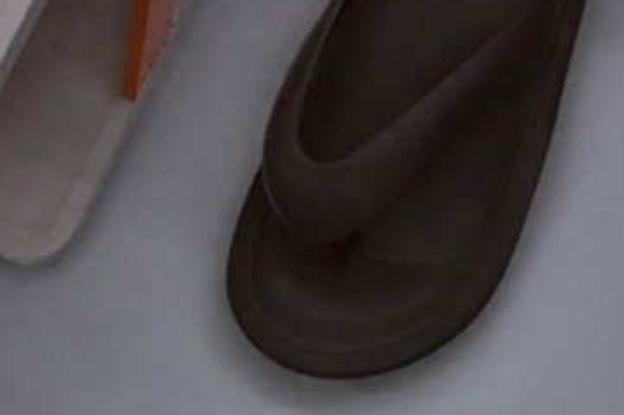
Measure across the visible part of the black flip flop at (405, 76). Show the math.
True span ≈ 11.4 cm
Endpoints: (302, 42), (554, 126)
Apparent span = sqrt((554 - 302)^2 + (126 - 42)^2) = 266 px
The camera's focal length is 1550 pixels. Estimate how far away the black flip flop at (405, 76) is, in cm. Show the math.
Distance from the camera = focal length * true span / apparent span = 1550 * 11.4 / 266 = 66.4 cm
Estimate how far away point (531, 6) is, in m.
0.65
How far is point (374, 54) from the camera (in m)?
0.68
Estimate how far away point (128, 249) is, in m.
0.67
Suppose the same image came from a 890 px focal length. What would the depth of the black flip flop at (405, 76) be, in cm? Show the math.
Distance from the camera = focal length * true span / apparent span = 890 * 11.4 / 266 = 38.1 cm
